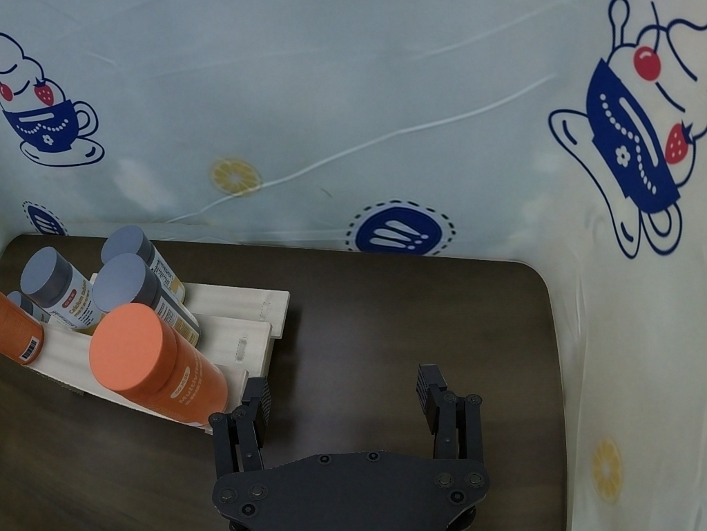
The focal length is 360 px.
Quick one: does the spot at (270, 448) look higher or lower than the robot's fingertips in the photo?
lower
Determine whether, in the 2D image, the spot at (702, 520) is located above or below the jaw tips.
below
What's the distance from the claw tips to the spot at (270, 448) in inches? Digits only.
9.1
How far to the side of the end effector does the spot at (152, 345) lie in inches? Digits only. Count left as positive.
3.8
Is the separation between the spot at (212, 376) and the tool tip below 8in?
yes
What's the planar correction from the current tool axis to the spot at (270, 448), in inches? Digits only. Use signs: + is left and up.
(2.9, -7.5)
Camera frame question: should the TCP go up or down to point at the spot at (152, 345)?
up
